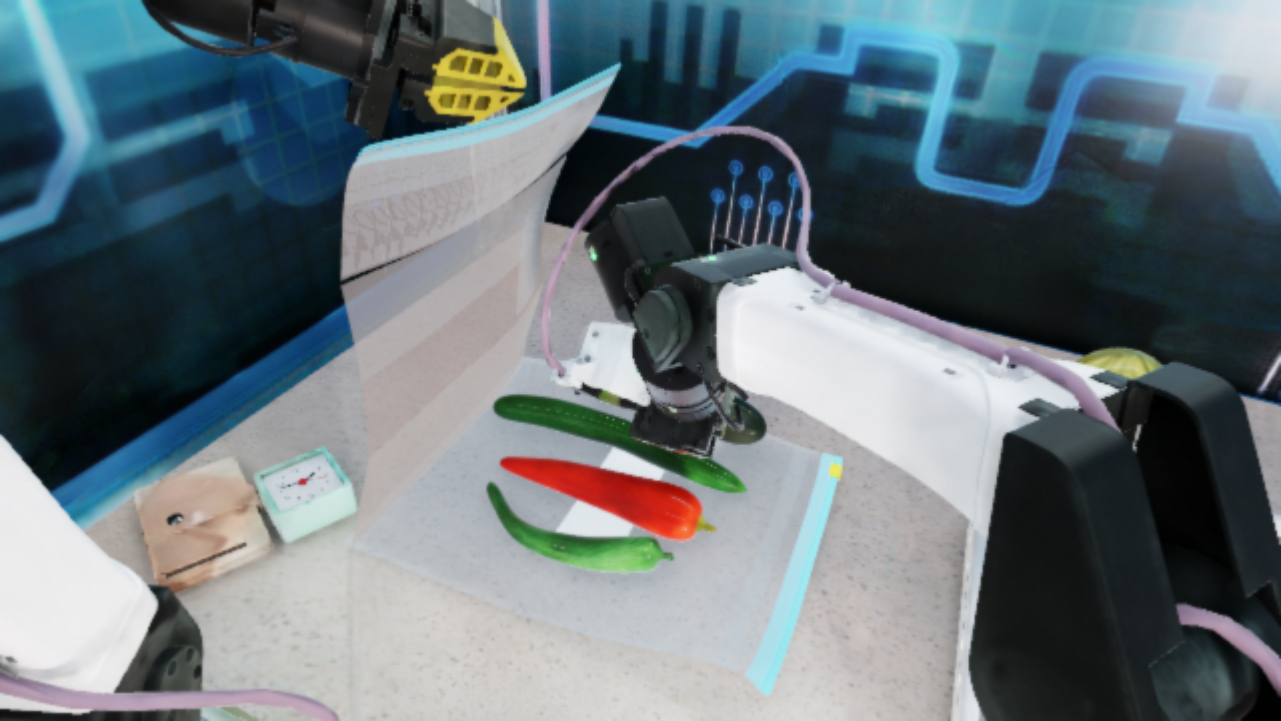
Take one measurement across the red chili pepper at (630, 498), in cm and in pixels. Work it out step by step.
Actual span ≈ 18.9 cm
Opposite edges: (504, 456), (716, 527)
Apparent span = √((716 − 504)² + (527 − 456)²) = 224 px
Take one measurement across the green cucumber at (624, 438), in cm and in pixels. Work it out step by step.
Actual span ≈ 21.9 cm
Opposite edges: (500, 397), (738, 477)
Apparent span = √((738 − 500)² + (477 − 397)²) = 251 px
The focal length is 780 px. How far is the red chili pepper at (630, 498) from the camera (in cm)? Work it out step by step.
Distance = focal length × actual span / apparent span = 780 × 18.9 / 224 = 65.8 cm
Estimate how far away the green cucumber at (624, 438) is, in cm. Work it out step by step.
Distance = focal length × actual span / apparent span = 780 × 21.9 / 251 = 68.1 cm
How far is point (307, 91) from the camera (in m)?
0.766
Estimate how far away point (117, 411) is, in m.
0.676
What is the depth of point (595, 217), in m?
1.053
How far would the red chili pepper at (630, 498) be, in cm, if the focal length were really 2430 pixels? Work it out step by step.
Distance = focal length × actual span / apparent span = 2430 × 18.9 / 224 = 205.0 cm
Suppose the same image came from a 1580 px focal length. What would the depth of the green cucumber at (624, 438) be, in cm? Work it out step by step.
Distance = focal length × actual span / apparent span = 1580 × 21.9 / 251 = 137.9 cm
